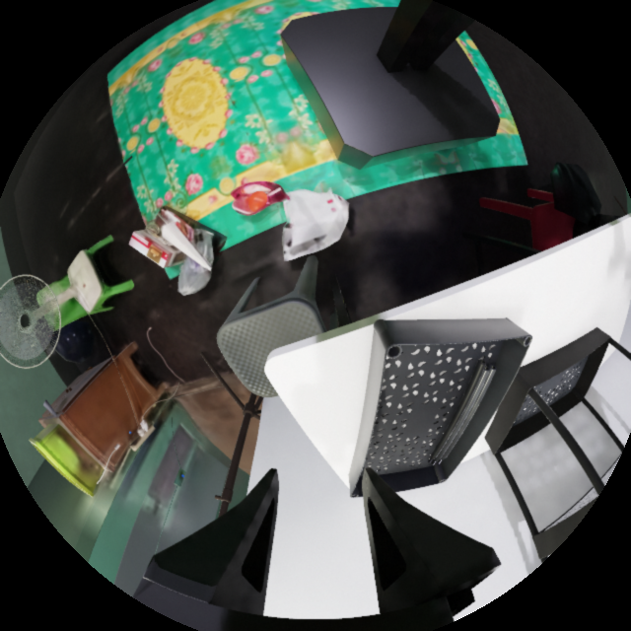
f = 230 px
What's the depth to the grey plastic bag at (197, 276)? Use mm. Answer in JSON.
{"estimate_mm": 749}
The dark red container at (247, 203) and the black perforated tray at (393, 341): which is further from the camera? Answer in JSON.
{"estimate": "dark red container"}
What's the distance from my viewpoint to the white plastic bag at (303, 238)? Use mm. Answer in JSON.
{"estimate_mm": 700}
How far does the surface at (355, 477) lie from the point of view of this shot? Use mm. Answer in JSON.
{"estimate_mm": 301}
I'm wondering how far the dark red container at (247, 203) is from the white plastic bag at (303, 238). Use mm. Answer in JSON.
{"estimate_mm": 264}
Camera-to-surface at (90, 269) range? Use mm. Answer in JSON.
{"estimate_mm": 663}
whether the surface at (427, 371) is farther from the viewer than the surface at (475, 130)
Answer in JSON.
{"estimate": false}
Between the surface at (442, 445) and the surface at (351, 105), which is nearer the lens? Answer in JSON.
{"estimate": "surface at (442, 445)"}
